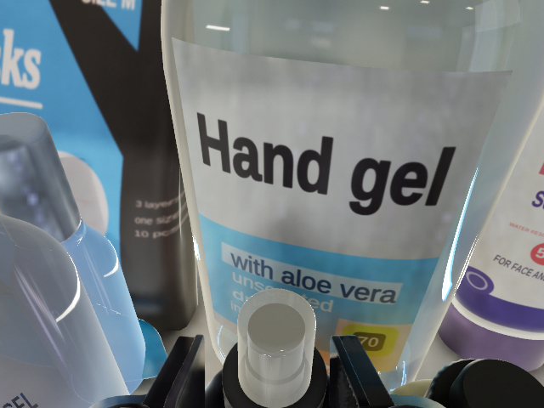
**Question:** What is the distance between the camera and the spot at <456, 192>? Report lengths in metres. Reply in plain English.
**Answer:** Close to 0.10 m.

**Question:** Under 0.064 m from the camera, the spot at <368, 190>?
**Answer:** Nope

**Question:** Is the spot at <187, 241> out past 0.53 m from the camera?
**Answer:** Nope

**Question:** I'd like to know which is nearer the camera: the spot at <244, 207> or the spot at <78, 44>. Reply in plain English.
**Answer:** Closer: the spot at <244, 207>

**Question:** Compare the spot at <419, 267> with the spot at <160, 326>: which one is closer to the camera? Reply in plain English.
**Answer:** The spot at <419, 267> sits closer.

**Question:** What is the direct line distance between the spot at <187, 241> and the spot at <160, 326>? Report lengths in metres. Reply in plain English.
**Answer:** It's about 0.05 m.

